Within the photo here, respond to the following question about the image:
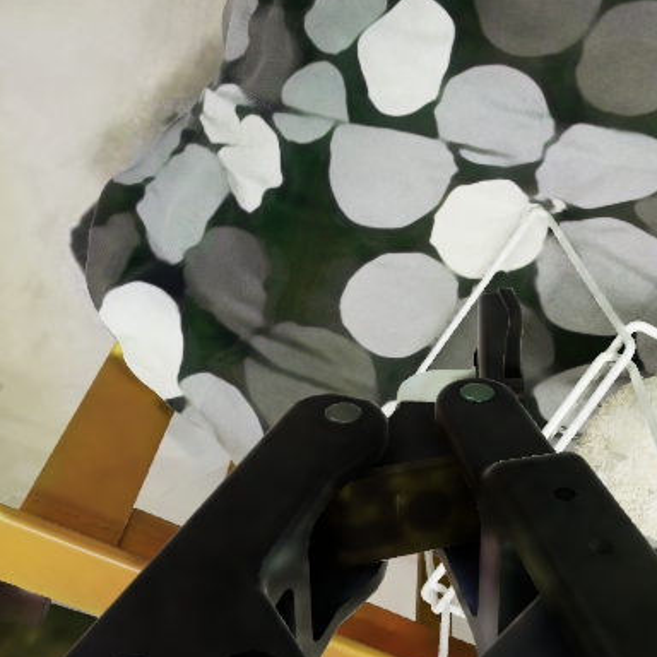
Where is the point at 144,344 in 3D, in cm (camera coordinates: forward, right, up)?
(80.8, -15.8, -1.3)

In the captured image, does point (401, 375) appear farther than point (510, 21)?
Yes

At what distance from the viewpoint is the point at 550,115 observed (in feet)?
1.91

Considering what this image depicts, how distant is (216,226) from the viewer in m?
0.79

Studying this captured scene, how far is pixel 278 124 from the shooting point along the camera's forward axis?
0.72 metres

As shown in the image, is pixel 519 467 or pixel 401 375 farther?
pixel 401 375

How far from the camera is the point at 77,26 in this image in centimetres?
140.0

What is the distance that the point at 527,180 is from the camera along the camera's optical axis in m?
0.61

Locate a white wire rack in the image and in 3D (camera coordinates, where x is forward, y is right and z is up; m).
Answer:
(613,315), at (0.509, 0.169, 0.007)

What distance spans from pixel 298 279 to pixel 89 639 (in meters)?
0.63

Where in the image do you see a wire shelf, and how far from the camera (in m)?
(637, 380), 0.474 m

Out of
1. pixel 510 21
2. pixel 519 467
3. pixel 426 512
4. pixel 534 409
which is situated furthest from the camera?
pixel 534 409

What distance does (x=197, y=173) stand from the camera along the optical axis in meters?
0.81

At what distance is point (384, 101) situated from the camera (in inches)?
24.81

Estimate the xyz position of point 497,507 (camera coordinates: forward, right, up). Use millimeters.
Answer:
(100, 19, -20)

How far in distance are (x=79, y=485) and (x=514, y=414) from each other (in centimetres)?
64.5

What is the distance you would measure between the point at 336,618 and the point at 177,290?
696 millimetres

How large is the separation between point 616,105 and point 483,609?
528 mm

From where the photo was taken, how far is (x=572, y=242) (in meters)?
0.65
